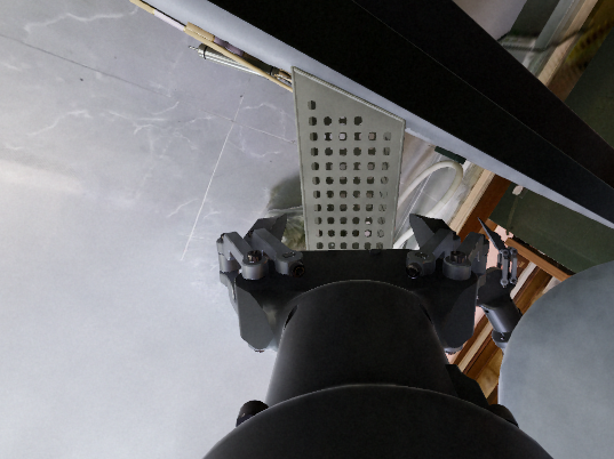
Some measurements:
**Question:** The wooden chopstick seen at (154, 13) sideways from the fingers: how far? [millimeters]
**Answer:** Approximately 218 mm left.

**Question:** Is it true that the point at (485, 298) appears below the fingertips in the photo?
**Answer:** Yes.

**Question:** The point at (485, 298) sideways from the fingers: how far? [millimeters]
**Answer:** Approximately 230 mm right.

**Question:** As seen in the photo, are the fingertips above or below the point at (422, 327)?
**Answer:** The fingertips appear above the point at (422, 327) in the photo.

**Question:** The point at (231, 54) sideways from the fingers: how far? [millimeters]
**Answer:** Approximately 133 mm left.

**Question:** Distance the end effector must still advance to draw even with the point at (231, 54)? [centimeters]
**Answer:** About 17.0 cm, forward only.

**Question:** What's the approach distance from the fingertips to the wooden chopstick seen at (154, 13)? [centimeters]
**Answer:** 17.0 cm or so.

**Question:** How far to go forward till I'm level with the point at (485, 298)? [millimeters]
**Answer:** Approx. 239 mm.

